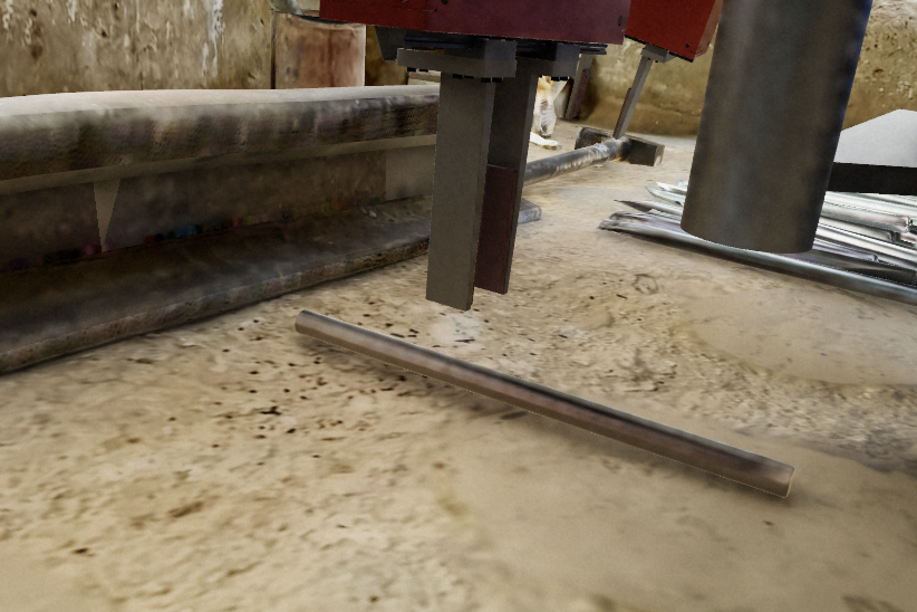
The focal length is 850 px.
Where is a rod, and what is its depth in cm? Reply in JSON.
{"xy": [868, 284], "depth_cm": 54.8}
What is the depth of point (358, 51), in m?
1.060
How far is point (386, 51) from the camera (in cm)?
34.7
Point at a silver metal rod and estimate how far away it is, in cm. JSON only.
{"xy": [653, 439], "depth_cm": 32.9}
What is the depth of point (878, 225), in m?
0.630
